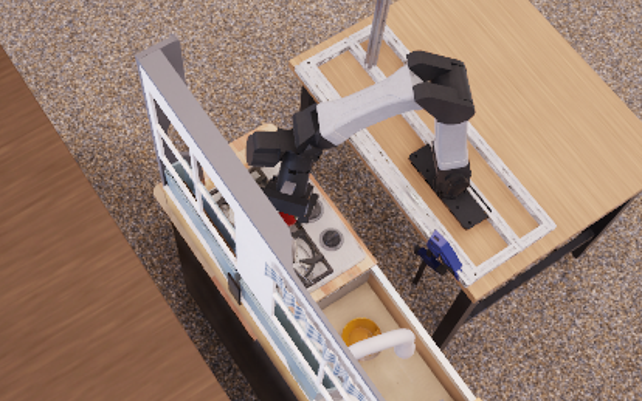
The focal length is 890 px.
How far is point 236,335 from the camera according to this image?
1928mm

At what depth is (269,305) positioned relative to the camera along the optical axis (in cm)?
143.5

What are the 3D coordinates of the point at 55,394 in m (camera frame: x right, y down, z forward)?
(-0.446, 0.325, 1.475)

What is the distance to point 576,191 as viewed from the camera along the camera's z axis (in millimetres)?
1869

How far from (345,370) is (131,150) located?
1414 mm

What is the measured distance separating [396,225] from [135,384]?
106.4 centimetres

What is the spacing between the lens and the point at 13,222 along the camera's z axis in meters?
1.60

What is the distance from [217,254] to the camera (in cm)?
161.9

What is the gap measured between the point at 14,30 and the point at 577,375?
71.79 inches

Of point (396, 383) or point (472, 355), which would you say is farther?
point (472, 355)

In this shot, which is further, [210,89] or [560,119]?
[210,89]

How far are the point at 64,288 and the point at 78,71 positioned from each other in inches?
44.49

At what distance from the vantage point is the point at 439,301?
7.571ft

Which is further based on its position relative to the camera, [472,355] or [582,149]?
[472,355]

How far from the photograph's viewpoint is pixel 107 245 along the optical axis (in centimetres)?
159.3

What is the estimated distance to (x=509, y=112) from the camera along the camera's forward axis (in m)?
1.94

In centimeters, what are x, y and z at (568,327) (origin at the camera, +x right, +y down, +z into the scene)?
(63.3, 32.6, 230.1)
